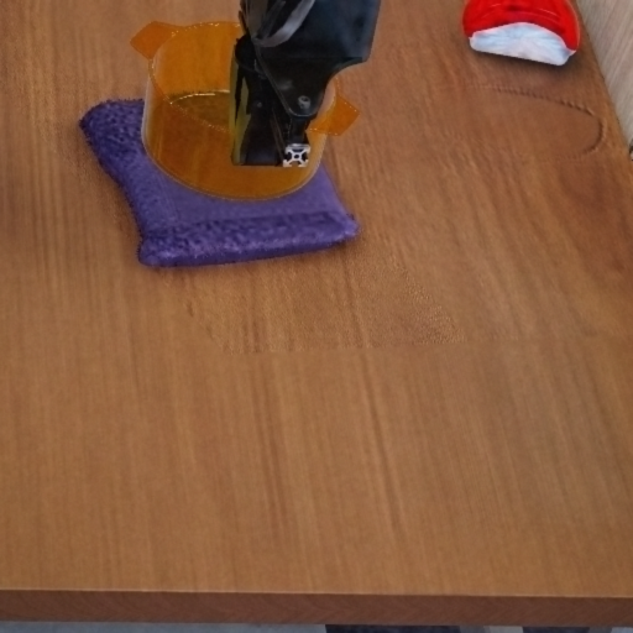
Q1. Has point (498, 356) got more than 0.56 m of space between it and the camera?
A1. yes

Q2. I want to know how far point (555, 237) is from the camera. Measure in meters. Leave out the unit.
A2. 1.083

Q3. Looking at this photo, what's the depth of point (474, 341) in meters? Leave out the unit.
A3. 1.020

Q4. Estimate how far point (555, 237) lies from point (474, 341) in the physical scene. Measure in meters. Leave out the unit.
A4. 0.089

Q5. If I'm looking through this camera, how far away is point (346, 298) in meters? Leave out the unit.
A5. 1.028

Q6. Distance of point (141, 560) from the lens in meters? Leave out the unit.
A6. 0.895

